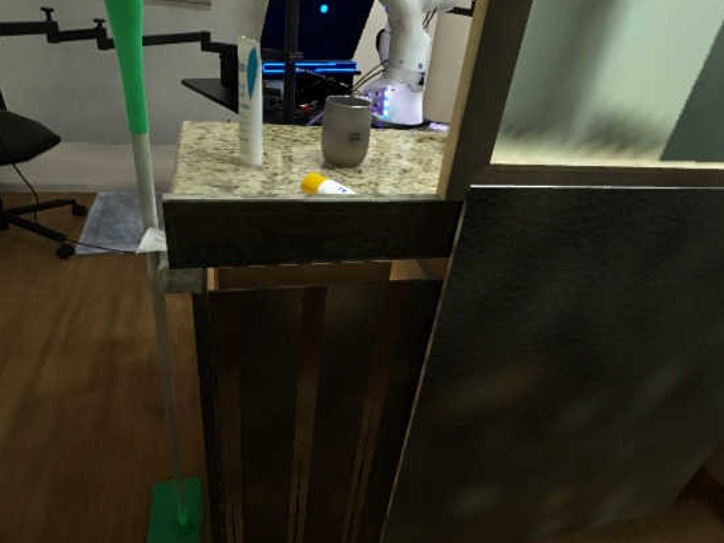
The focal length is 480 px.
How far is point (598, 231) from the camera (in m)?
0.67
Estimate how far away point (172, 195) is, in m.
0.50
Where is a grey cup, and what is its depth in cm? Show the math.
Pixel: (339, 152)
Opposite edges: (342, 168), (349, 95)
Size in pixels = √((349 - 342)² + (168 - 95)²) = 73 px
Real size ≈ 13.3 cm
Distance = focal length × real size / size in pixels = 480 × 13.3 / 73 = 87.5 cm
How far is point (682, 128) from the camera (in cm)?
62.7
